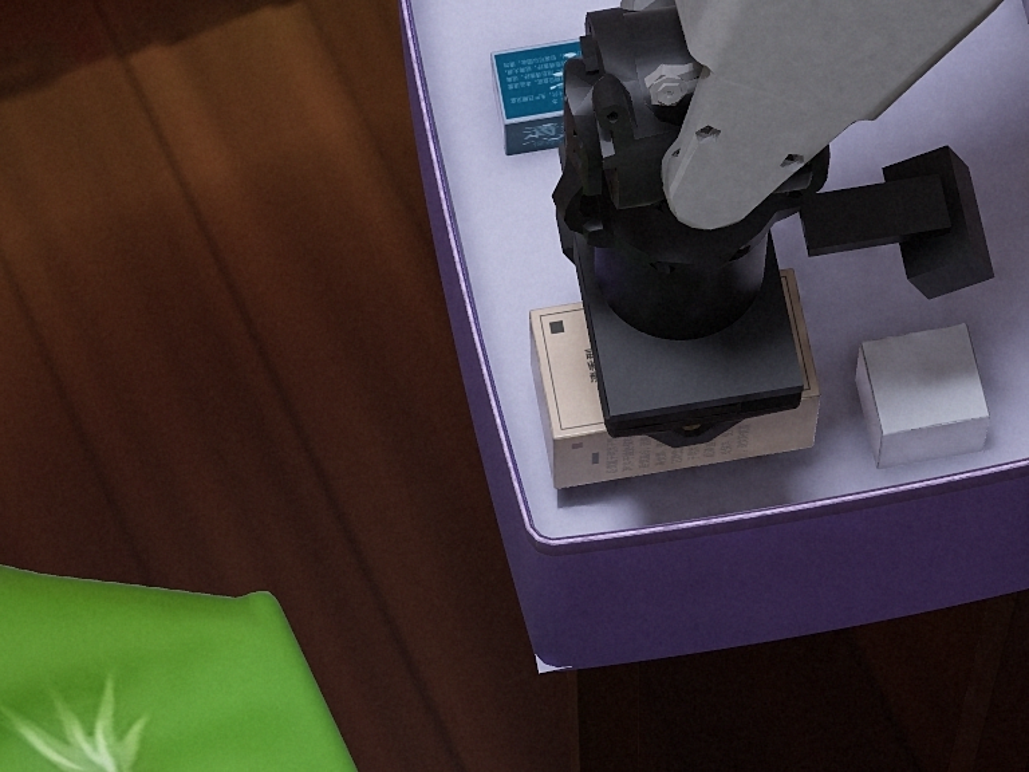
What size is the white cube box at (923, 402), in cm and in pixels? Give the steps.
Real size: about 4.9 cm
Edge pixels: (911, 333), (934, 459)
Size in the image = sqrt((934 - 911)^2 + (459 - 333)^2) = 128 px
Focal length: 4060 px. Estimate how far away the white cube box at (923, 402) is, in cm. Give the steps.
Distance from the camera = focal length * real size / size in the image = 4060 * 4.9 / 128 = 155.4 cm
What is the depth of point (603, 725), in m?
1.63
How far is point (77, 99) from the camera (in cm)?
210.9
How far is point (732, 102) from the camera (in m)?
1.19
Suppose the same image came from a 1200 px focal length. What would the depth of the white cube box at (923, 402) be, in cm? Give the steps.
Distance from the camera = focal length * real size / size in the image = 1200 * 4.9 / 128 = 45.9 cm
